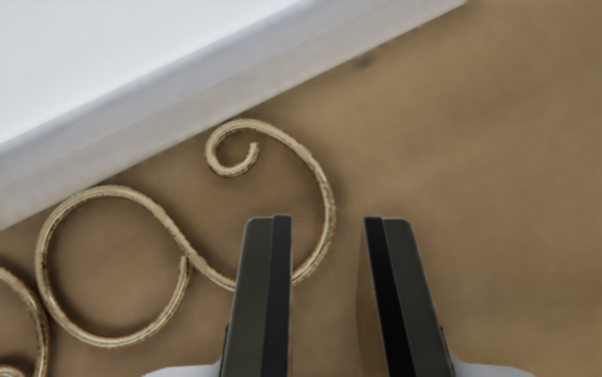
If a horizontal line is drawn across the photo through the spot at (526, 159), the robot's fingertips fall below it.
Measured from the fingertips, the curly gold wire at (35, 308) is 3 inches away.
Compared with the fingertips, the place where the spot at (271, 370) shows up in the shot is lower.
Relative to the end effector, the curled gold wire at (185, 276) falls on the left.
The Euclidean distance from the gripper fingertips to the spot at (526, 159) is 2 inches.
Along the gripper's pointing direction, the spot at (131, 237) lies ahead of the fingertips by 1 inch.
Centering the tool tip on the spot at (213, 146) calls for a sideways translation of 1 inch to the left.
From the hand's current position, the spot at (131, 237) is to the left.
